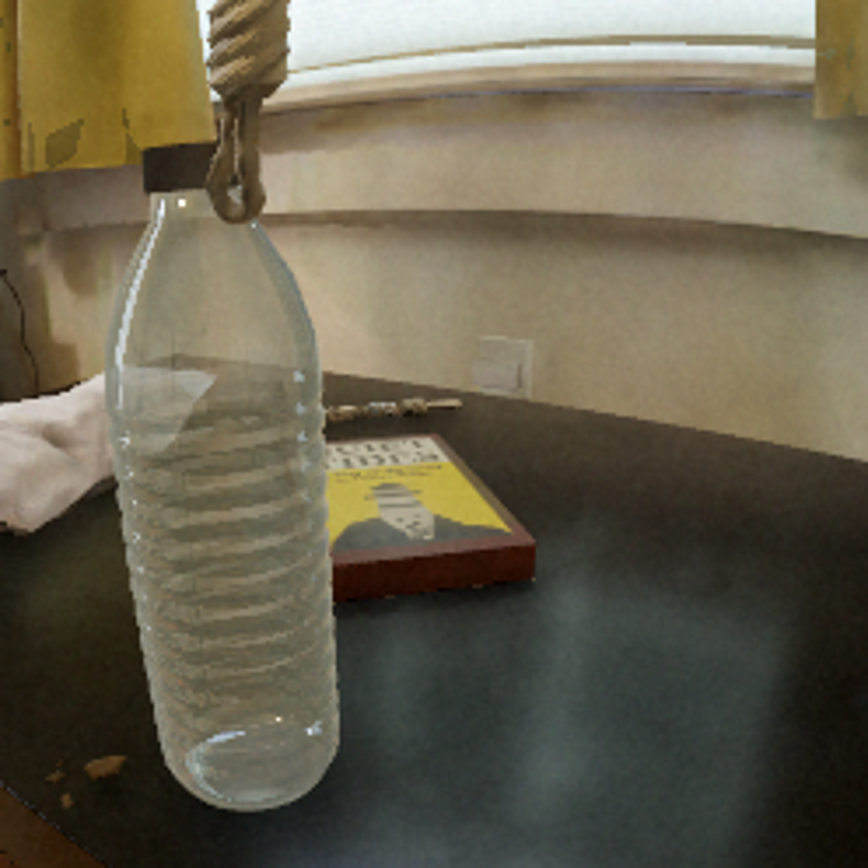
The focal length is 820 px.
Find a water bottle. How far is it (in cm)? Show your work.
Pixel: (232, 582)
Endpoints: (119, 483), (324, 469)
Apparent size = √((324 - 119)² + (483 - 469)²) = 205 px
Real size ≈ 5.5 cm
Distance from the camera = focal length × real size / apparent size = 820 × 5.5 / 205 = 22.0 cm
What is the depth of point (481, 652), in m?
0.338
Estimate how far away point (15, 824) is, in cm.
26.7
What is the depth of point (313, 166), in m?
1.143
